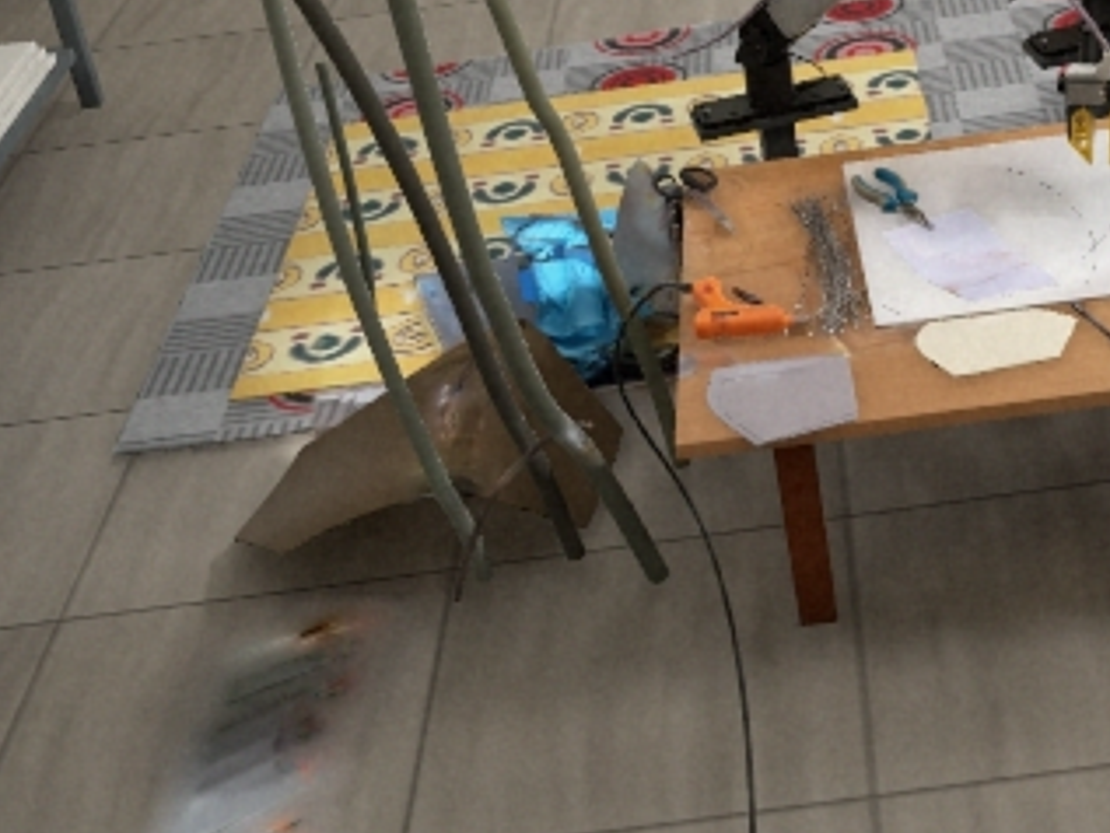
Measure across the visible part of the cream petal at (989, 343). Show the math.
Actual size ≈ 15.7 cm
Edge pixels: (918, 353), (1071, 333)
Size in pixels = √((1071 - 918)² + (353 - 333)²) = 154 px
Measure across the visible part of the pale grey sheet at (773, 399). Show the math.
Actual size ≈ 14.5 cm
Edge pixels: (711, 412), (854, 384)
Size in pixels = √((854 - 711)² + (412 - 384)²) = 146 px
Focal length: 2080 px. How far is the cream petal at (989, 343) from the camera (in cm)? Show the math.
Distance = focal length × actual size / size in pixels = 2080 × 15.7 / 154 = 212.1 cm
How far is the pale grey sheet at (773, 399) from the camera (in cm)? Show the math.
Distance = focal length × actual size / size in pixels = 2080 × 14.5 / 146 = 206.6 cm
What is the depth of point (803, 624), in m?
2.224
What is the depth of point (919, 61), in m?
3.492
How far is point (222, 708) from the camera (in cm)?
221.9
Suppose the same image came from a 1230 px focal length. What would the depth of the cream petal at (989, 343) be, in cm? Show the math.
Distance = focal length × actual size / size in pixels = 1230 × 15.7 / 154 = 125.4 cm
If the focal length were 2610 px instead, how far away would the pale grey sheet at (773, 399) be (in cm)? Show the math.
Distance = focal length × actual size / size in pixels = 2610 × 14.5 / 146 = 259.2 cm
